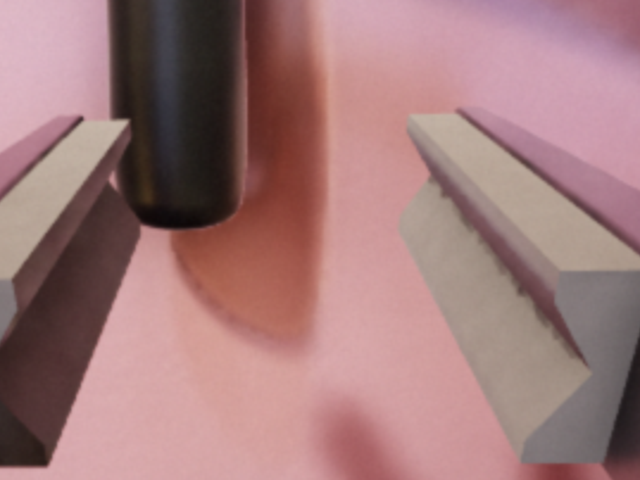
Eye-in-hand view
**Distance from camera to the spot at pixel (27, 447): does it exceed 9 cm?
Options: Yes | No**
No

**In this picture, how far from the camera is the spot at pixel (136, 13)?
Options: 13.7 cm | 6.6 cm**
13.7 cm

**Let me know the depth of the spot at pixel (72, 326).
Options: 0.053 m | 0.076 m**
0.076 m

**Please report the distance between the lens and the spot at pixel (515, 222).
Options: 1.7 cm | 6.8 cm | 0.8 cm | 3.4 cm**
6.8 cm

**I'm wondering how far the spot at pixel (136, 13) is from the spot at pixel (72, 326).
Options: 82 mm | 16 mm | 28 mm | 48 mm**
82 mm

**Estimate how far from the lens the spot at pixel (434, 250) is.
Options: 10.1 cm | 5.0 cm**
10.1 cm

